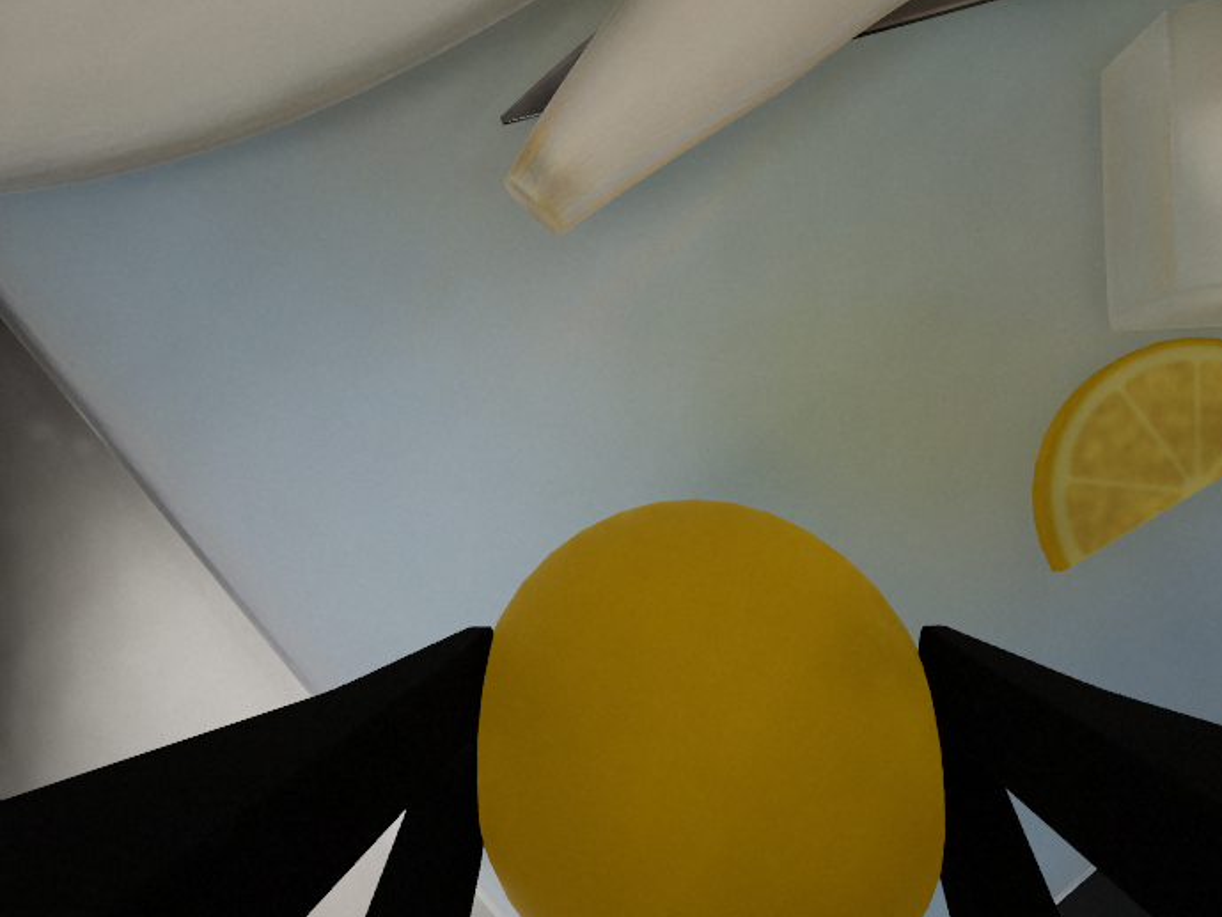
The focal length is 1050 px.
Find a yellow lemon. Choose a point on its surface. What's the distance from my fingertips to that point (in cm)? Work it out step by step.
Where the fingertips would meet: at (706, 675), depth ≈ 12.2 cm
Yellow lemon: at (738, 745), depth ≈ 9.5 cm
Forward = object depth − fingertip depth = 9.5 − 12.2 = -2.7 cm
Right of the fingertips ≈ 0.2 cm
Down from the fingertips ≈ 0.0 cm
Total distance = √(forward² + right² + down²) = √((-2.7)² + 0.2² + 0.0²) = 2.7 cm
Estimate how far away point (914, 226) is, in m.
0.189
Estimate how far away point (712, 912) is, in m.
0.092
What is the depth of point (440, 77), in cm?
19.0
